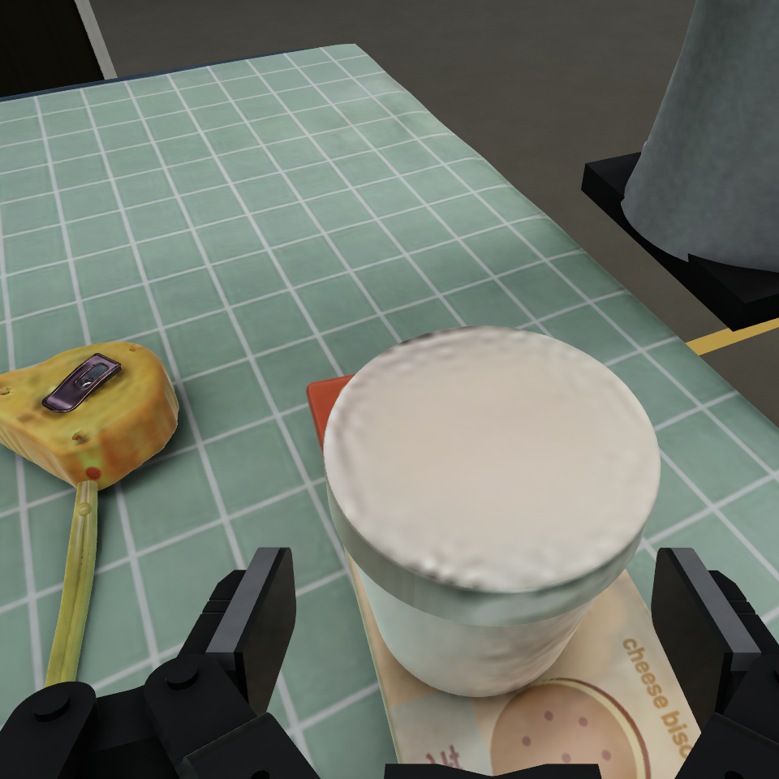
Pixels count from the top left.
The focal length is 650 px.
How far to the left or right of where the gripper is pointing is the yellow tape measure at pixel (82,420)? left 161 millimetres
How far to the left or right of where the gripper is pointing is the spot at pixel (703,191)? right 140 millimetres
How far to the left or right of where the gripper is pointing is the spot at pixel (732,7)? right 134 millimetres
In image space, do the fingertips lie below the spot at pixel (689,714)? no
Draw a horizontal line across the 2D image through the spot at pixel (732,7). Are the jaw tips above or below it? below
